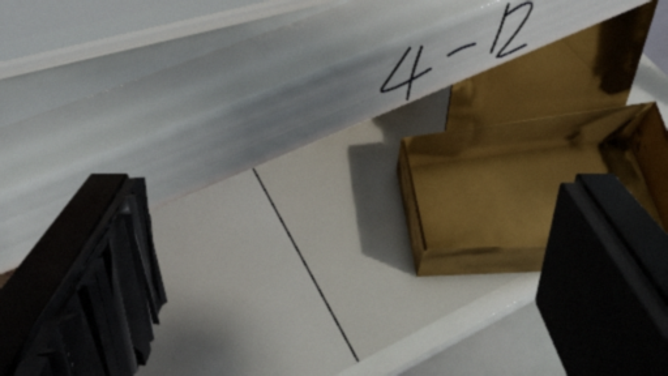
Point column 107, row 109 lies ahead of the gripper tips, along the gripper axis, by 11.8 centimetres.
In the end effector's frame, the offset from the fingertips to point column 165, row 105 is 6.6 centimetres to the left, 2.2 centimetres down and 12.0 centimetres forward.
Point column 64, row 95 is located 16.5 centimetres from the end effector's fingertips.
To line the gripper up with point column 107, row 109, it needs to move 8.7 centimetres to the left.
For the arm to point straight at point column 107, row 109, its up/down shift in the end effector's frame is 2.3 centimetres down.
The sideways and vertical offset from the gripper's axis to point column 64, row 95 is 10.5 centimetres to the left and 2.0 centimetres down.
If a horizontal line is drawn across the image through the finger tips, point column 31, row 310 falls below it.
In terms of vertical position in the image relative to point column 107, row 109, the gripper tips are further down.
